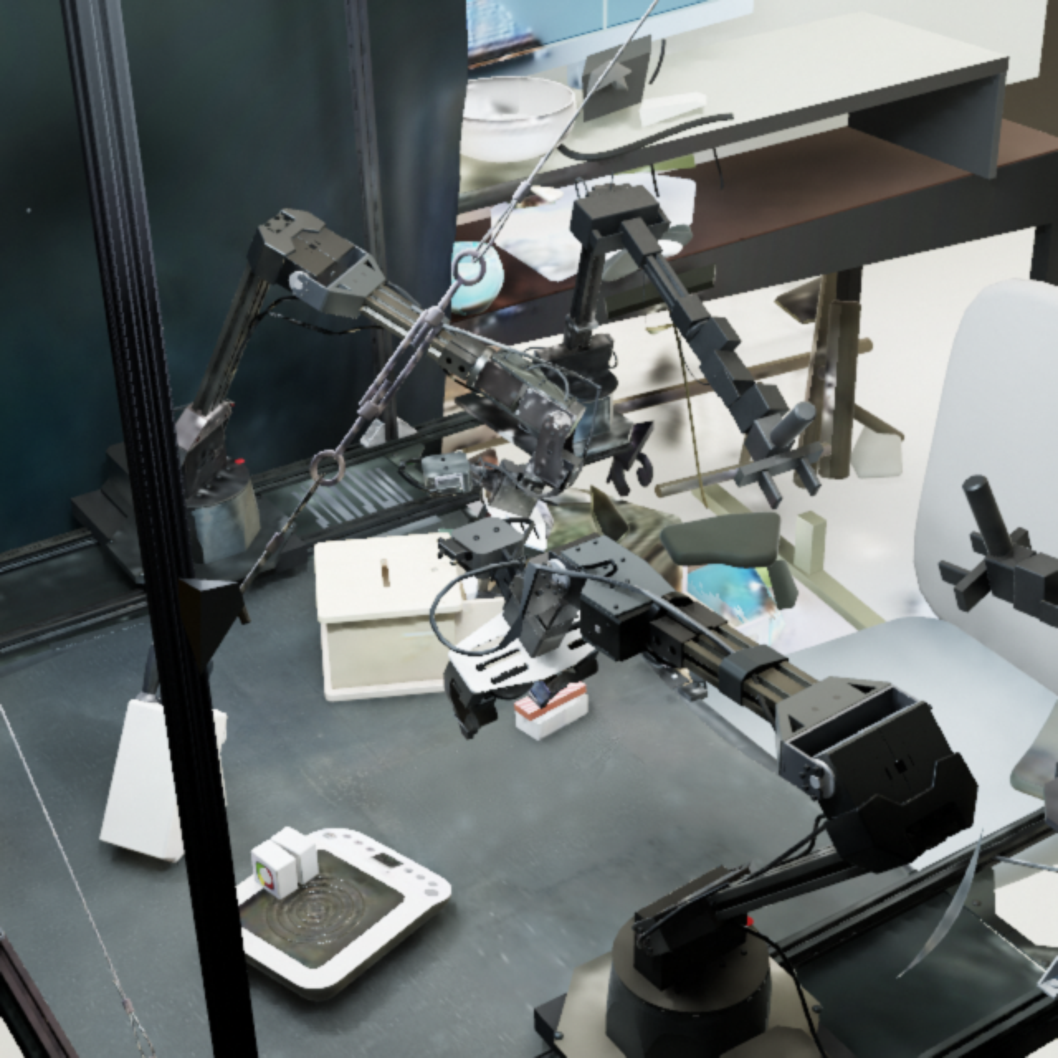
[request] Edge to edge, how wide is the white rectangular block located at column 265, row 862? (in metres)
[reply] 0.05m
